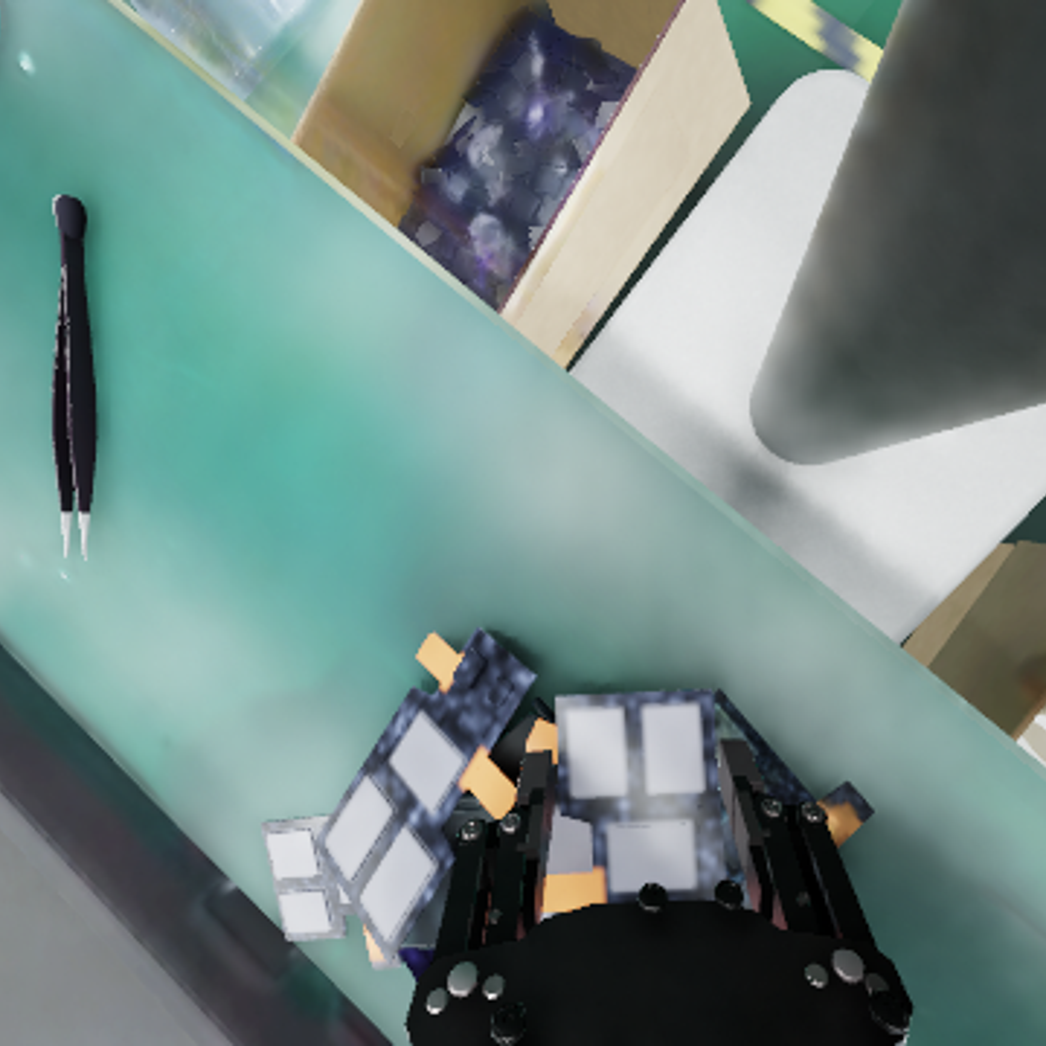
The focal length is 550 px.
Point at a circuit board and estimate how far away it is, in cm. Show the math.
Location: (390, 797)
Edges: (360, 919), (508, 651)
Size in the image = sqrt((508 - 360)^2 + (919 - 651)^2) = 306 px
Real size ≈ 9.5 cm
Depth = focal length * real size / size in the image = 550 * 9.5 / 306 = 17.1 cm
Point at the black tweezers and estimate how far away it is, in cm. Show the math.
Location: (82, 411)
Edges: (75, 197), (75, 502)
Size in the image = 502 - 197 = 305 px
Real size ≈ 12.0 cm
Depth = focal length * real size / size in the image = 550 * 12.0 / 305 = 21.6 cm
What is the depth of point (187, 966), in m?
0.19
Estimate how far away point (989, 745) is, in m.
0.17
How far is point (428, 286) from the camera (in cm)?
19.3
